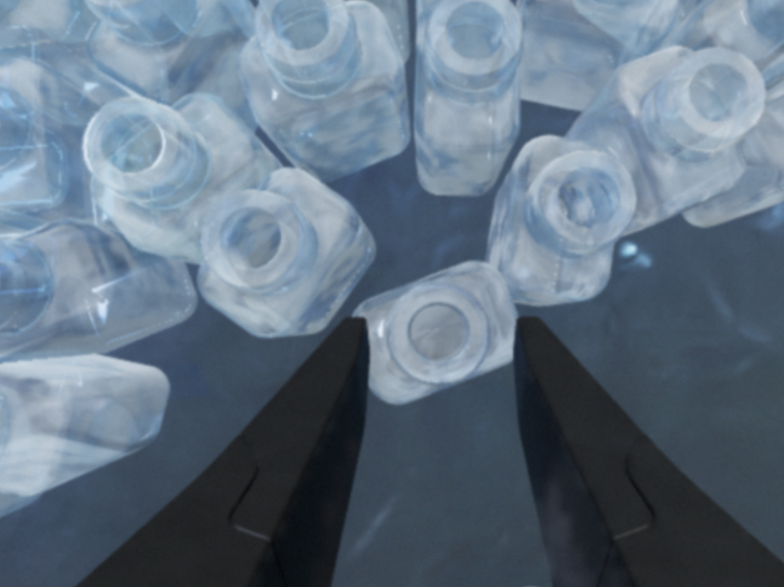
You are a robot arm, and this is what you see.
Operator: The clear bottle @ (259, 246) within 100 mm of the fingers' ends? (Y/N)
Robot: Y
Operator: Does the spot at (771, 210) appear on the left or right relative to the tool tip? Use a full sentence.
Robot: With respect to the fingers, the spot at (771, 210) is located on the right.
Operator: Project the fingertip-to-spot at (771, 210) vector onto the approach axis: how long is it in mm? Use a full sentence.
Robot: Along the gripper's pointing direction, the spot at (771, 210) lies ahead of the fingertips by 81 mm.
